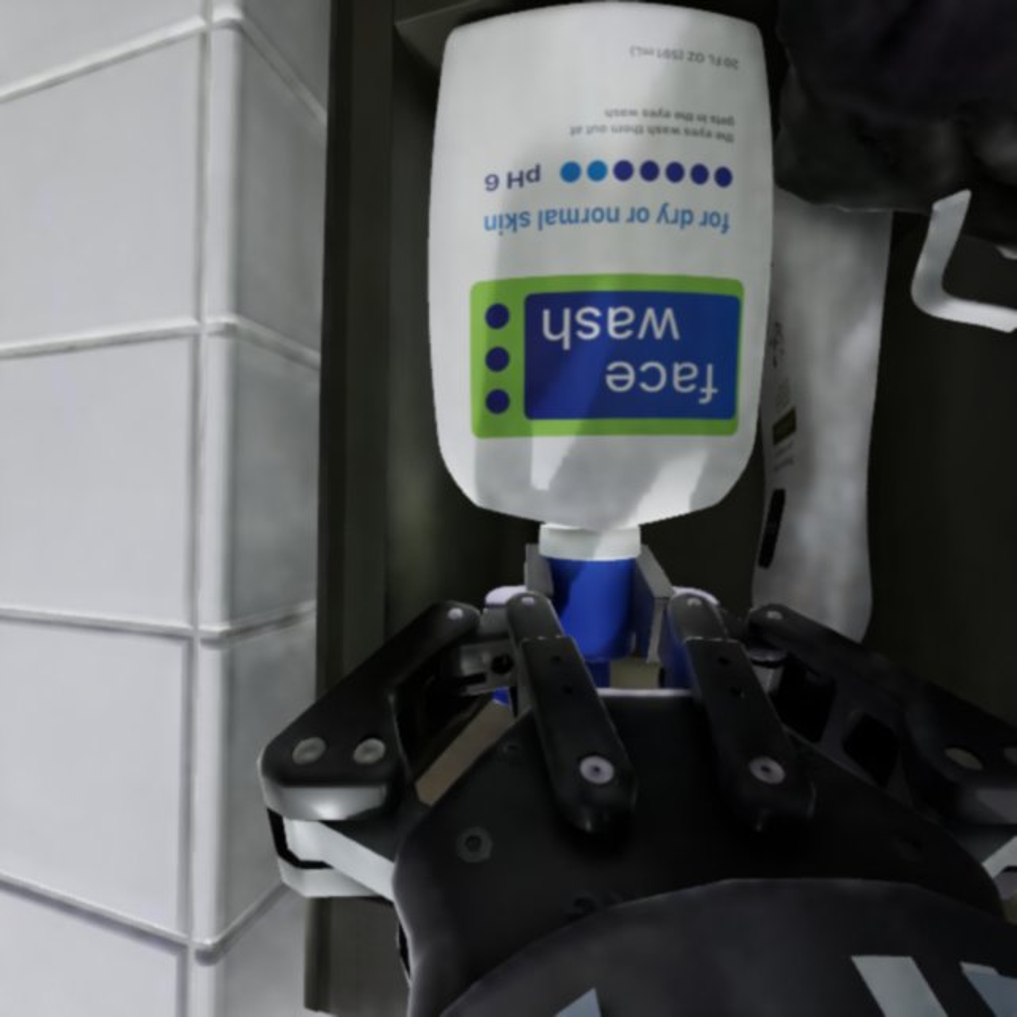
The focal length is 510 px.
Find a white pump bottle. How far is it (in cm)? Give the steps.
Location: (642, 237)
Endpoints: (429, 281), (768, 281)
Size in pixels = 768 - 429 = 339 px
Actual size ≈ 9.5 cm
Depth = focal length * actual size / size in pixels = 510 * 9.5 / 339 = 14.3 cm
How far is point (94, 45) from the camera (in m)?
0.135
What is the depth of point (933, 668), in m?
0.223
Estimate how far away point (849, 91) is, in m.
0.137
